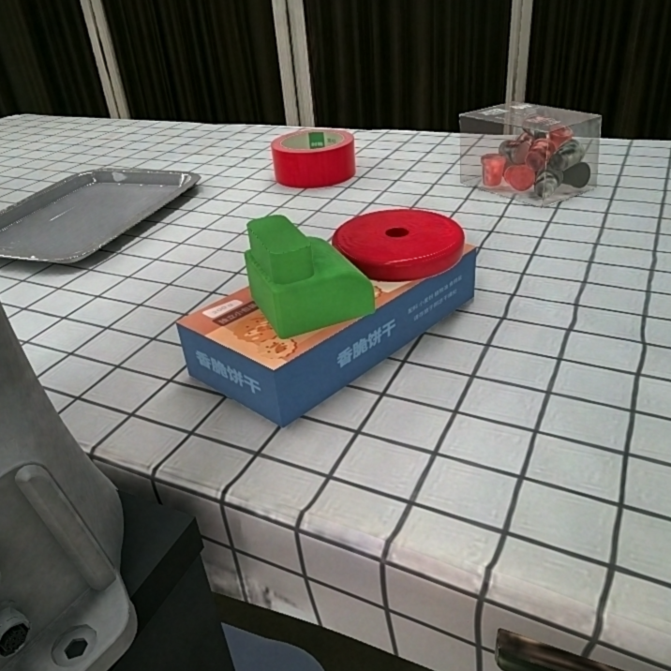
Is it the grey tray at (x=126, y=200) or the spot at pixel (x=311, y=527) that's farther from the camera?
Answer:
the grey tray at (x=126, y=200)
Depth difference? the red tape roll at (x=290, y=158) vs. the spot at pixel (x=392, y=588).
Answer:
about 40.8 cm
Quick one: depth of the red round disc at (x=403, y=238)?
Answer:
about 44.1 cm
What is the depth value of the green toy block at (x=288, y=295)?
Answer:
about 35.9 cm
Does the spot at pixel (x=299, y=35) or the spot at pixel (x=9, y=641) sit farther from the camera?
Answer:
the spot at pixel (x=299, y=35)
